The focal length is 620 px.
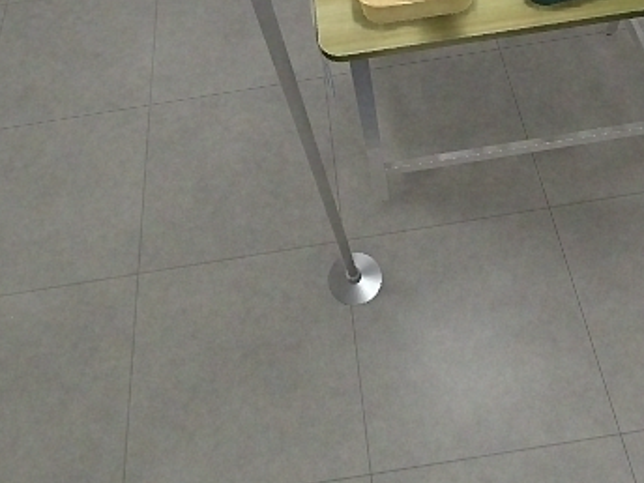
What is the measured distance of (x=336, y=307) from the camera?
1.754 meters

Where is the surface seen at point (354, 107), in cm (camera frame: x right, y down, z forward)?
(11.2, -44.3, 199.0)

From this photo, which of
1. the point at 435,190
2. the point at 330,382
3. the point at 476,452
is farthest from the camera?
the point at 435,190

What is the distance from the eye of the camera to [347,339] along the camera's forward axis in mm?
1717

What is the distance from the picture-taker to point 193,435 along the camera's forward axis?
1.697m

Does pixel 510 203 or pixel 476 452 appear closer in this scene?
pixel 476 452

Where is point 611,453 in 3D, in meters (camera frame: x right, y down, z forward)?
(0.685, 0.487, 1.511)

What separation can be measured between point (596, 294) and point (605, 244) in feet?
0.492

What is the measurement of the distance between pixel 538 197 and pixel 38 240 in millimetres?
1498

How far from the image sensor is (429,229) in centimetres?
179.2

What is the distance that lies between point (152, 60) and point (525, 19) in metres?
1.478

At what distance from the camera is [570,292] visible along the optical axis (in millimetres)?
1659

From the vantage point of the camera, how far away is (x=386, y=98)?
6.512ft

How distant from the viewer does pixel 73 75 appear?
2.228 meters

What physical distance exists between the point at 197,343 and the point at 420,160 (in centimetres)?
77.8

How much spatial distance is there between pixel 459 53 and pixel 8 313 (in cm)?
158.0

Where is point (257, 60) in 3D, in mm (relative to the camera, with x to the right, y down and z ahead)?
(-220, -636, 2128)

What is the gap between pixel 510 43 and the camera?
78.31 inches

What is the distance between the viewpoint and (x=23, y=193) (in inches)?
81.26

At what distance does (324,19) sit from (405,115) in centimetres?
79.4

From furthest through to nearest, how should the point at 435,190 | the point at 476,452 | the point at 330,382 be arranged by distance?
the point at 435,190 > the point at 330,382 > the point at 476,452

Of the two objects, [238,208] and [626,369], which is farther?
[238,208]

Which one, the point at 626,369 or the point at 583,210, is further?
the point at 583,210
